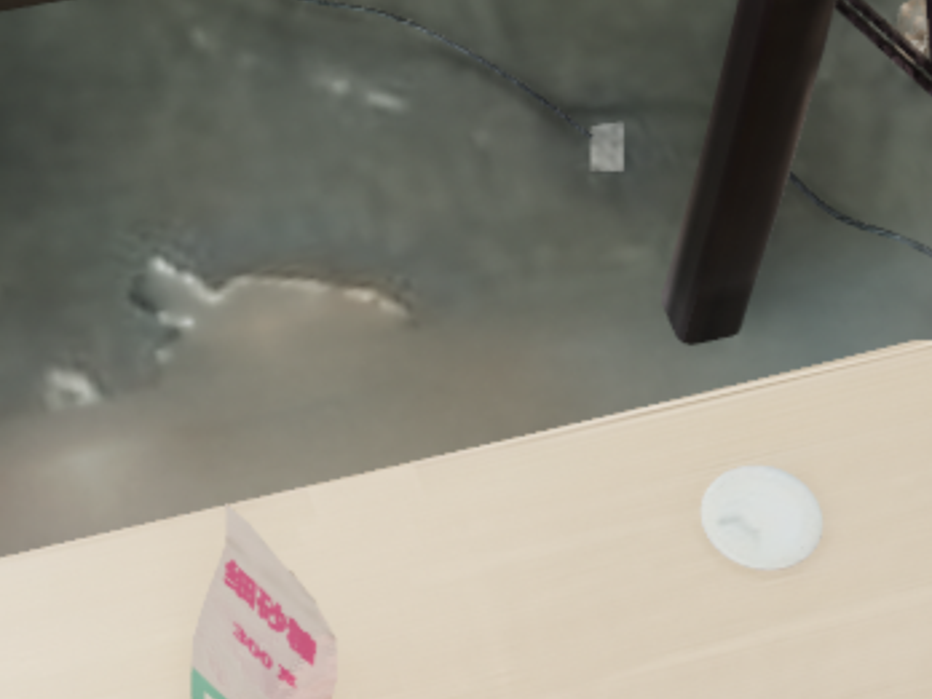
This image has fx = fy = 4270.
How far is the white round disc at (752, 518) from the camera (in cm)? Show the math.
Physical span ≈ 7.6 cm
Edge pixels: (701, 518), (822, 518)
Span in pixels = 822 − 701 = 121 px
Distance = focal length × physical span ÷ span in pixels = 4270 × 7.6 ÷ 121 = 268.2 cm
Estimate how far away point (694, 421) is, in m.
2.700
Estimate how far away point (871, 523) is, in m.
2.663
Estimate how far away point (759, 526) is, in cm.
265.3
